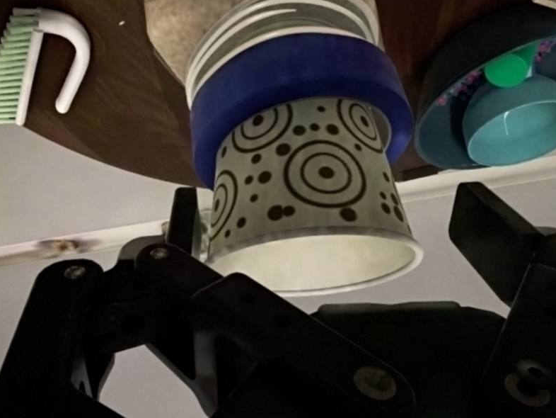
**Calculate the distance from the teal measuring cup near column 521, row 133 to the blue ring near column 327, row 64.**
375 millimetres

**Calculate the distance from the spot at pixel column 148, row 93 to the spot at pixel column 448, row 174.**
822 millimetres

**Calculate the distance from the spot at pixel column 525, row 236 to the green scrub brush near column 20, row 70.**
340 millimetres

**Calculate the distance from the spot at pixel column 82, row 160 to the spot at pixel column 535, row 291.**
1178 millimetres

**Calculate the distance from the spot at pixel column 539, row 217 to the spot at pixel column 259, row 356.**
1146 millimetres

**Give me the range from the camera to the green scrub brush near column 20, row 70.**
330 millimetres

